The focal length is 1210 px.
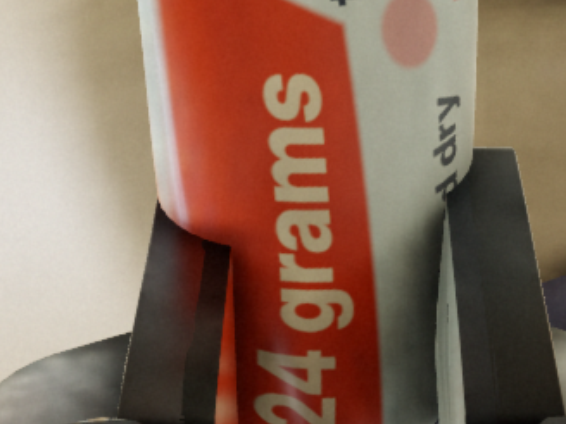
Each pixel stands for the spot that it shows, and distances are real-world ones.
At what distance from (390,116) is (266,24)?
0.045 feet

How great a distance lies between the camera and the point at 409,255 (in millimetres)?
109

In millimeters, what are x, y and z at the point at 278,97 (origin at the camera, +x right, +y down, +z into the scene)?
(0, -10, 102)

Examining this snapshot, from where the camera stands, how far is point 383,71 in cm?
10.4

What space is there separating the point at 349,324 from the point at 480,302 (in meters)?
0.01

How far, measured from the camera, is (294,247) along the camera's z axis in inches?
4.13

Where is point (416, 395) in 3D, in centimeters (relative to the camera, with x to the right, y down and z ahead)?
(1.3, 1.7, 11.3)

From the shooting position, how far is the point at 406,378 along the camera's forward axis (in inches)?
4.40

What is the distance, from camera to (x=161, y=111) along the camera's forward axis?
105 mm

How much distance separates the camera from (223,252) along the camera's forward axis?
10.5 cm

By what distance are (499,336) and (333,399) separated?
0.02 metres

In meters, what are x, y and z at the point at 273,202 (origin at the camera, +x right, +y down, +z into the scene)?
(-0.001, -0.001, 0.104)

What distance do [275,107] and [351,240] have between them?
0.01 metres

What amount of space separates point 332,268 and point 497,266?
0.01 m

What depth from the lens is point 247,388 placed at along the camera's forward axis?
0.361 feet

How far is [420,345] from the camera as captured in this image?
4.40 inches

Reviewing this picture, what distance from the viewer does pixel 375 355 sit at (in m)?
0.11
